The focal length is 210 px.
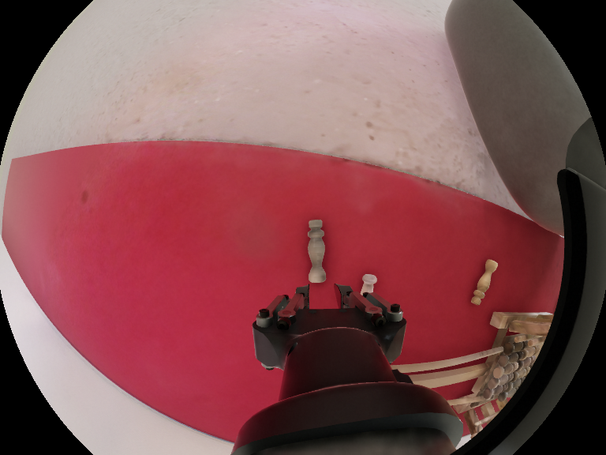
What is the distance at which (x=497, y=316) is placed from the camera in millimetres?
233

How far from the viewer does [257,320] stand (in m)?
0.111

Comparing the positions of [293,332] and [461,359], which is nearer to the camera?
[293,332]

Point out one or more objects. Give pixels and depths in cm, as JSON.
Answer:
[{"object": "turned wooden spindle", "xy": [316, 251], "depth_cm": 24.6}]

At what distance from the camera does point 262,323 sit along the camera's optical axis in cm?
11.0

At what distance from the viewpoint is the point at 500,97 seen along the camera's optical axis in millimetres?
150

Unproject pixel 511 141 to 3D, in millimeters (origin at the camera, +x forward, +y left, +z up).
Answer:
(163, -269, 110)

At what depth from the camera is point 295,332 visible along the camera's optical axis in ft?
0.344

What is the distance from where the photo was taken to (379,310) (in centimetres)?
11.4

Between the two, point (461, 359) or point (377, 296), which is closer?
point (377, 296)

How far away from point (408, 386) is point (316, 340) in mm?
48

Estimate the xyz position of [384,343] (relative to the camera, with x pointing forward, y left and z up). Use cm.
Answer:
(9.5, -4.3, -6.1)

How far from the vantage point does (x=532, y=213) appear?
0.193m

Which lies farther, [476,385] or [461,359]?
[476,385]

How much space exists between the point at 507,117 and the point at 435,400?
313 mm

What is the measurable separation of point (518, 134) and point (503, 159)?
0.050 metres

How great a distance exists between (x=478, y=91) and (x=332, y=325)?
1.150ft

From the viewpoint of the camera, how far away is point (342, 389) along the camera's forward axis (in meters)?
0.038
